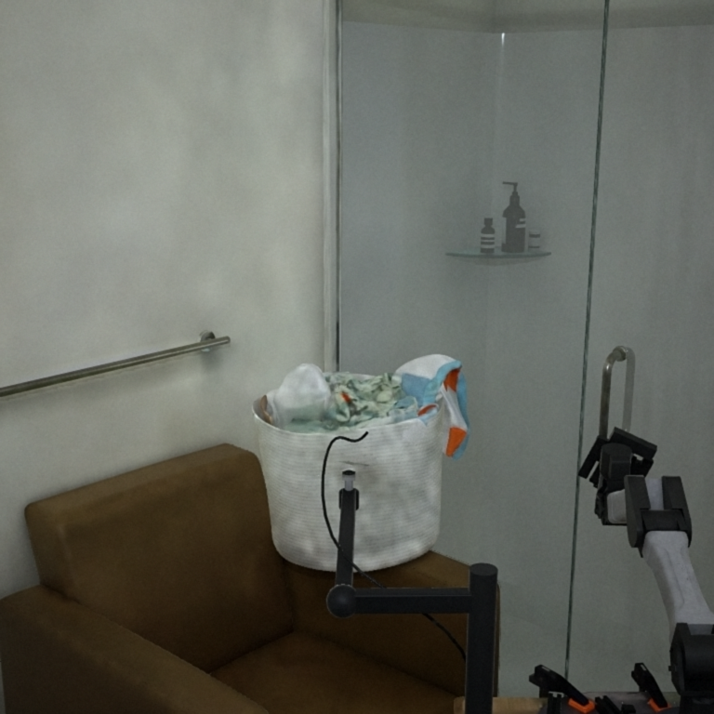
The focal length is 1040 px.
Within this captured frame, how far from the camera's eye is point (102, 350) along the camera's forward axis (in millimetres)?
2234

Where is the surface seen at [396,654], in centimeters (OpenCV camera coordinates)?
(8.7, 65.6, 229.8)

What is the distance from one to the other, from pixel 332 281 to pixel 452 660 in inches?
40.45

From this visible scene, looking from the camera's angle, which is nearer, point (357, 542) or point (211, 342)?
point (357, 542)

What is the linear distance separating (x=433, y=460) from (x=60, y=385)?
799 mm

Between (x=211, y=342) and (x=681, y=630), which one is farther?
(x=211, y=342)

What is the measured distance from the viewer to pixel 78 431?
222.3cm

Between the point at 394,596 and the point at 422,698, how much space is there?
1047 millimetres

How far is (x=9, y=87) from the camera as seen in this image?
1971 millimetres

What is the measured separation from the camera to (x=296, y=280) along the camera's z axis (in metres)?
2.651

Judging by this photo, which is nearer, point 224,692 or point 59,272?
point 224,692

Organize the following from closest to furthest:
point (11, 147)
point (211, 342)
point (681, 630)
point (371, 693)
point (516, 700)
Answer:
point (681, 630) < point (516, 700) < point (11, 147) < point (371, 693) < point (211, 342)

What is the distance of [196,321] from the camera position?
242.1cm

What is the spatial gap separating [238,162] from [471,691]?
152.1 cm

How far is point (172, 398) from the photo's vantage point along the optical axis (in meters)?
2.405

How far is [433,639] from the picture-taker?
7.252ft

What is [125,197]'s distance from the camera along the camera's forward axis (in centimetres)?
221.1

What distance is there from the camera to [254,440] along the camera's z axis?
2.634m

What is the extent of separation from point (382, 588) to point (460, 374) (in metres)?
1.208

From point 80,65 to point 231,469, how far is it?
37.01 inches

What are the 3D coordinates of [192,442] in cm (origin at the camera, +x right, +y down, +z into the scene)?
(-39.1, 20.5, 247.7)

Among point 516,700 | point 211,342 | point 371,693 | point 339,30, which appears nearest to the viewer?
point 516,700

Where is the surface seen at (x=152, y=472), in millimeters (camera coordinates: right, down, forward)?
(-458, 258, 2323)
